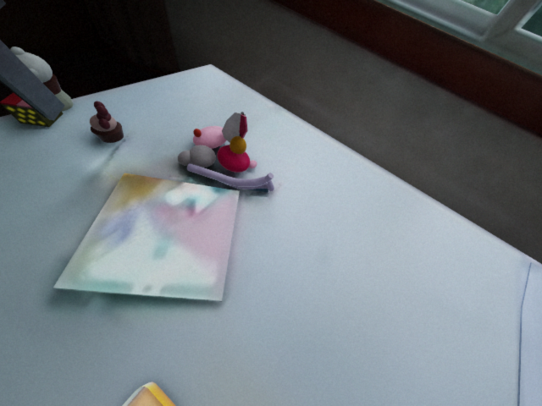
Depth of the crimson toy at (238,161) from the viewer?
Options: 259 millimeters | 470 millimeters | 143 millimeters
259 millimeters
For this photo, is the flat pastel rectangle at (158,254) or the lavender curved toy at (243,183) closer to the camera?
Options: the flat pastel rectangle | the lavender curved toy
the flat pastel rectangle
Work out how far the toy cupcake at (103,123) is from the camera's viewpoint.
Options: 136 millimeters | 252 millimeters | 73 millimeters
252 millimeters
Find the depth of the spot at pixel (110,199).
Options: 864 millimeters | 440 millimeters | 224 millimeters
224 millimeters
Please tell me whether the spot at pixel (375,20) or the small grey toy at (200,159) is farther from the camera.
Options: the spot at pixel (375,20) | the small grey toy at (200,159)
the spot at pixel (375,20)
